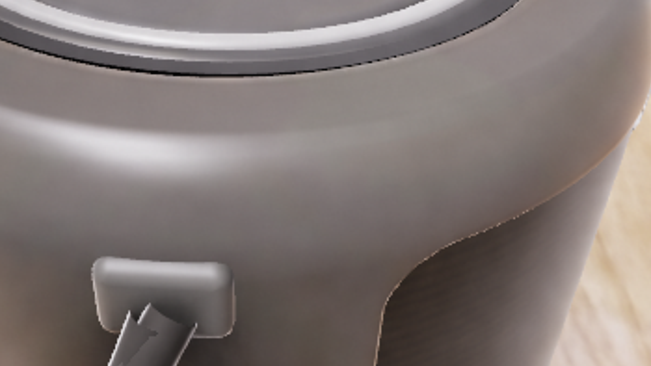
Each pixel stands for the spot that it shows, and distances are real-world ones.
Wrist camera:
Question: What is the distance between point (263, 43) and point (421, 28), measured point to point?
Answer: about 1.2cm

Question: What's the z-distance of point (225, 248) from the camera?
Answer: about 4.9cm

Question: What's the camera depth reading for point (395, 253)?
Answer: about 5.2cm

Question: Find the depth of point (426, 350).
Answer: about 6.1cm

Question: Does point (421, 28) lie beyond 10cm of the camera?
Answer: no

